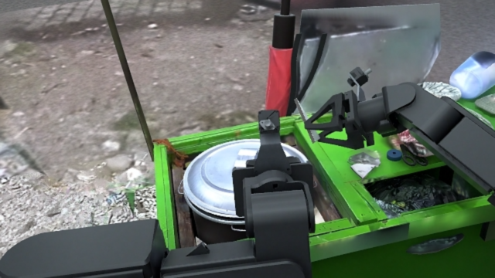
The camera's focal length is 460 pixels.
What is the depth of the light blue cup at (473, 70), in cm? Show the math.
Real span ≈ 8.9 cm
Edge pixels: (465, 61), (488, 89)
Span in pixels = √((488 − 465)² + (89 − 61)²) = 36 px
Depth = focal length × real span / span in pixels = 460 × 8.9 / 36 = 113.7 cm
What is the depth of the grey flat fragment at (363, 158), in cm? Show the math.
Real span ≈ 6.4 cm
Edge pixels: (348, 157), (379, 160)
Span in pixels = √((379 − 348)² + (160 − 157)²) = 31 px
Depth = focal length × real span / span in pixels = 460 × 6.4 / 31 = 95.0 cm
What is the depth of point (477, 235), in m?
0.929
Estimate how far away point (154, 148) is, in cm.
110.3
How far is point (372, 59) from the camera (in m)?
1.220
